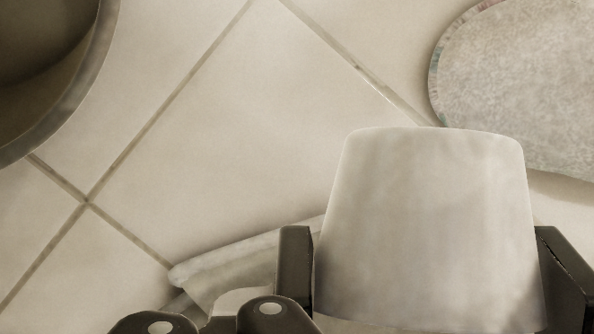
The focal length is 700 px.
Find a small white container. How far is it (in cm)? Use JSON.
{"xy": [464, 215], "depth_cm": 14.0}
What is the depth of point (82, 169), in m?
0.28
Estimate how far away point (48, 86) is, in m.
0.25
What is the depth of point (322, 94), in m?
0.28
